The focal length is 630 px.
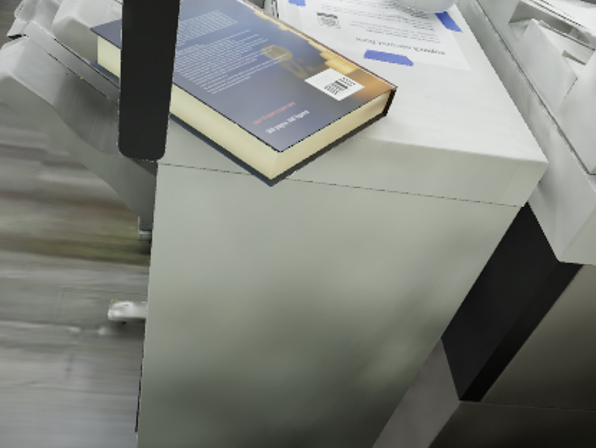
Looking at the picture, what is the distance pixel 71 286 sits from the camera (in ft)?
5.39

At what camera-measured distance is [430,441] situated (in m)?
0.93

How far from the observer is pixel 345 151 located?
25.23 inches

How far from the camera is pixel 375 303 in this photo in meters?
0.82

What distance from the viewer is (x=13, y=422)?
1.35 meters

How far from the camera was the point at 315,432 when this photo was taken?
41.07 inches

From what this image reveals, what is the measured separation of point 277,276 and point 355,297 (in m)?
0.11

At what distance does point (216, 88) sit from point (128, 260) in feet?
4.17

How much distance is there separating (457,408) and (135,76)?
0.68m

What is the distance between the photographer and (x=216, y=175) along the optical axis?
651 mm

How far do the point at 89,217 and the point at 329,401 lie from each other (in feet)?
3.68

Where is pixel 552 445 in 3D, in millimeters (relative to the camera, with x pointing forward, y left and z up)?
(953, -377, -330)

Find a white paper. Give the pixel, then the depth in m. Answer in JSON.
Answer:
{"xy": [410, 35], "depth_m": 0.835}

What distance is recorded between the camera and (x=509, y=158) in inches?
26.21

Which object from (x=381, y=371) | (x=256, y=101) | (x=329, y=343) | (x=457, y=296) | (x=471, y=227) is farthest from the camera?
(x=381, y=371)

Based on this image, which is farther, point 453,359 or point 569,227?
point 453,359

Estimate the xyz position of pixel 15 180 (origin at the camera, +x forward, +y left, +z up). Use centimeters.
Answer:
(187.2, 85.7, 13.2)

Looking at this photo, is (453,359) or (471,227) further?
(453,359)
